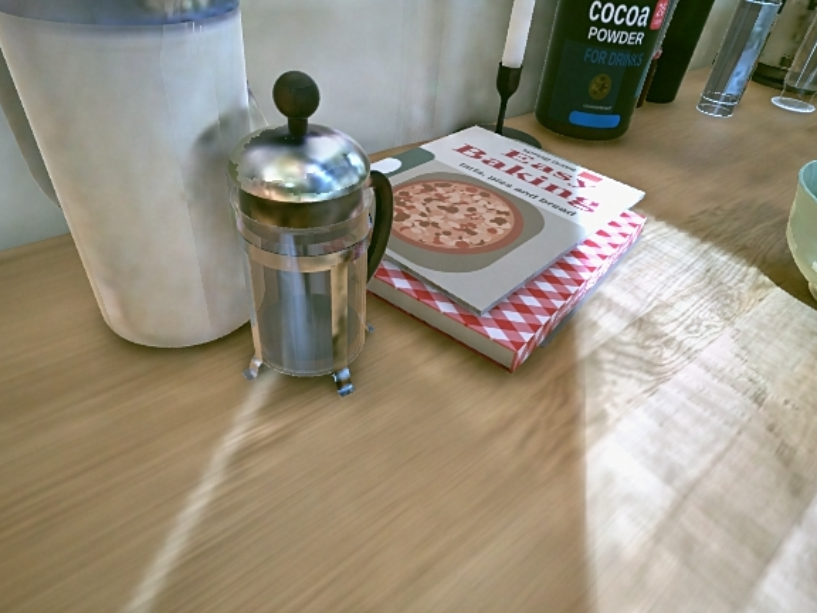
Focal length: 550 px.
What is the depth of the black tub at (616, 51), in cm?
67.5
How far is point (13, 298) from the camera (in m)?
0.392
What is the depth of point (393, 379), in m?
0.361
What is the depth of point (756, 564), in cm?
28.2
